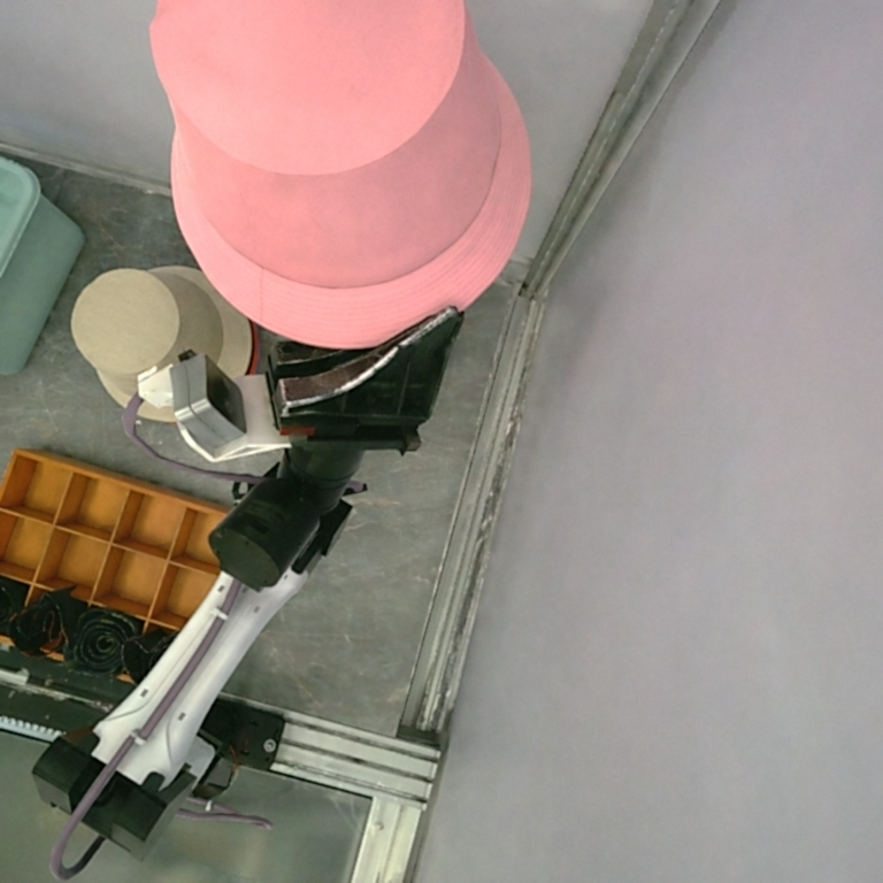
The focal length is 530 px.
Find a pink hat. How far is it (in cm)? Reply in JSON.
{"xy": [293, 197], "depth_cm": 23.7}
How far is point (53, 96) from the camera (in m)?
0.722
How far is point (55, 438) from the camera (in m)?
0.811
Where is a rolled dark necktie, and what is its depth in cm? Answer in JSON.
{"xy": [27, 628], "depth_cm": 74.7}
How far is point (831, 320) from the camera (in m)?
0.169
